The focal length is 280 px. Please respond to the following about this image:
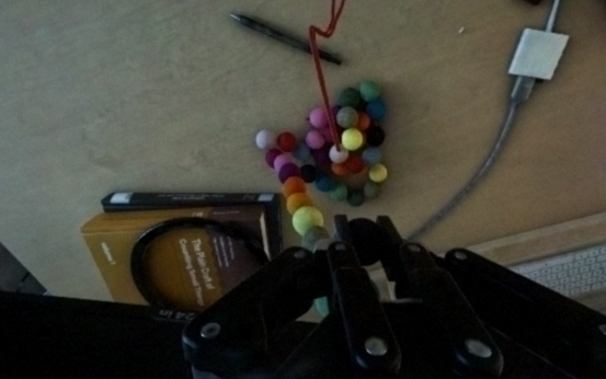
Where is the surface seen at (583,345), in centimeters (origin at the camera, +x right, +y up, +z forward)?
(7.7, -4.3, 7.0)

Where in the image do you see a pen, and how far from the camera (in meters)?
(305, 48), 0.348 meters

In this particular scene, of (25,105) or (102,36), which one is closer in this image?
(102,36)

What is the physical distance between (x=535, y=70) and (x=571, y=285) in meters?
0.400

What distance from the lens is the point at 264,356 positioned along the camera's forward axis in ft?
0.258

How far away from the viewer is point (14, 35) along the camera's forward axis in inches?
14.34

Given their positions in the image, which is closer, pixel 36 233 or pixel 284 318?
pixel 284 318

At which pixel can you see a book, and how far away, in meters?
(274, 205), 0.417 meters

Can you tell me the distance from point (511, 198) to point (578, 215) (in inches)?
5.20

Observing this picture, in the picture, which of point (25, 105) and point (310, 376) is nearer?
point (310, 376)

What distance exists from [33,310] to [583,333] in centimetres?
43.6

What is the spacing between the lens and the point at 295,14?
0.344 meters

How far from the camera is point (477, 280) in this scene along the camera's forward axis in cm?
11.6

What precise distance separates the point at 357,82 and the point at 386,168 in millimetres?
133

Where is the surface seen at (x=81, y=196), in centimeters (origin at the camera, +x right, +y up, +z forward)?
(-33.9, -1.2, 45.2)

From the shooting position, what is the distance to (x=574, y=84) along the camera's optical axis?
364 mm

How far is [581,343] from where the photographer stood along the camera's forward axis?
0.071 m

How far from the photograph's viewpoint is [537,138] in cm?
39.6

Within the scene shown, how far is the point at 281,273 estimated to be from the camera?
0.104 m

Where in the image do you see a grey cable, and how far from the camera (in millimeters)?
[524,84], 356 millimeters
